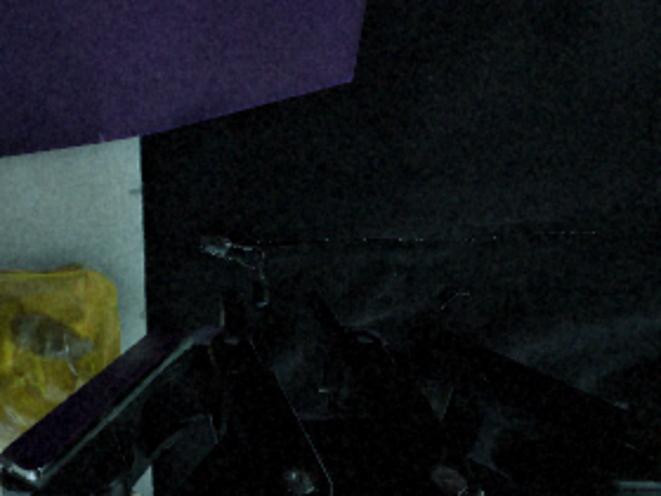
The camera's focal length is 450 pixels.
Is the separation between point column 251, row 199 and the camera under 10 inches?
A: Yes
B: No
A
Calculate the distance from point column 88, row 388 to point column 187, row 17.
A: 5 inches
B: 8 inches
A
From the viewpoint of this shot, is point column 119, row 135 under 4.8 inches away?
A: No
B: Yes
A
